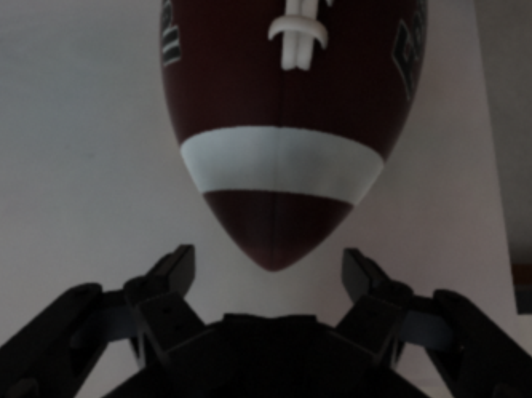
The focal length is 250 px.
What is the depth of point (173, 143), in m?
0.224
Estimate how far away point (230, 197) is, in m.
0.110
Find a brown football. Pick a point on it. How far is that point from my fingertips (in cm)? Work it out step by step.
Where the fingertips would meet: at (269, 258), depth ≈ 15.0 cm
Brown football: at (286, 40), depth ≈ 8.3 cm
Forward = object depth − fingertip depth = 8.3 − 15.0 = -6.7 cm
Right of the fingertips ≈ 0.7 cm
Down from the fingertips ≈ -8.8 cm
Distance = √(forward² + right² + down²) = √((-6.7)² + 0.7² + (-8.8)²) = 11.1 cm
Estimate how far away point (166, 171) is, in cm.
22.0
